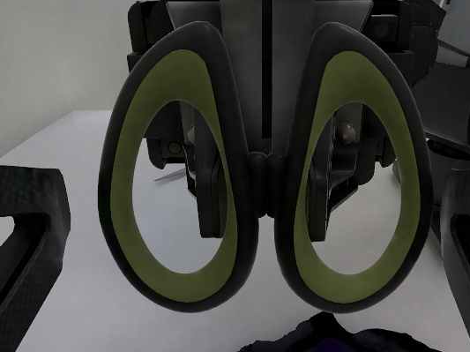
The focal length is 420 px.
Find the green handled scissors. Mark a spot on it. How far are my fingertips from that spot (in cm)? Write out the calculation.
Where the fingertips would meet: at (250, 198), depth ≈ 9.2 cm
Green handled scissors: at (199, 49), depth ≈ 7.4 cm
Ahead = object depth - fingertip depth = 7.4 - 9.2 = -1.8 cm
Right of the fingertips ≈ -0.8 cm
Down from the fingertips ≈ -2.7 cm
Total distance = √(ahead² + right² + down²) = √((-1.8)² + (-0.8)² + (-2.7)²) = 3.3 cm
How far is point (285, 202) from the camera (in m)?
0.078
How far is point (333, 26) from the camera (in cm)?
7.4
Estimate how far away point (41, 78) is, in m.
0.650
